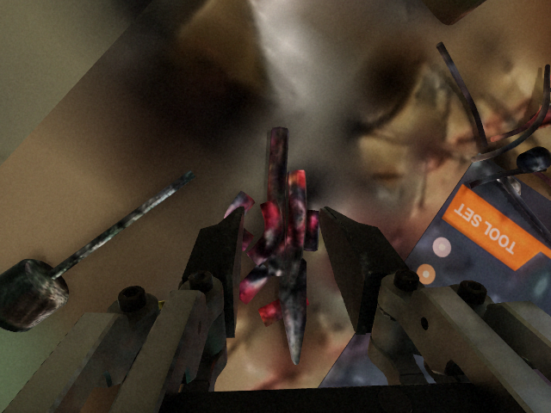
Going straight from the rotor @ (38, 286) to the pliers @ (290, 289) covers 5.9in.
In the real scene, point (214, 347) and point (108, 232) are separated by 6.5in, point to point.
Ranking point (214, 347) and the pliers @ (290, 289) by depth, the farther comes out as the pliers @ (290, 289).
